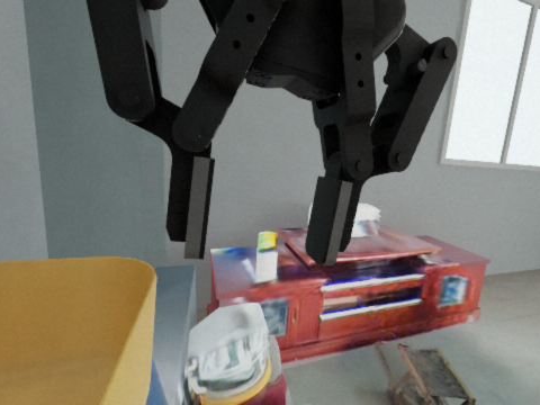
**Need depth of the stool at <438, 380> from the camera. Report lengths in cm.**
The depth is 88.1 centimeters.

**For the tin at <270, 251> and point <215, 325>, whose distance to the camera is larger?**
The tin at <270, 251> lies farther out.

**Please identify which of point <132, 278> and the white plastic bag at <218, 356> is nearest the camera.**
Point <132, 278>.

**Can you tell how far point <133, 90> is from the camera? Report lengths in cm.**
Estimated at 8.4 centimeters.

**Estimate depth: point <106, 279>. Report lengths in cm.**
The camera is 21.2 centimeters from point <106, 279>.

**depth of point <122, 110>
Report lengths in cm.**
8.4 centimeters from the camera.

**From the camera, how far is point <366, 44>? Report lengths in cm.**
9.0 centimeters, roughly.

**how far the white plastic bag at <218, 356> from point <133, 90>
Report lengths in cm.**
78.8 centimeters

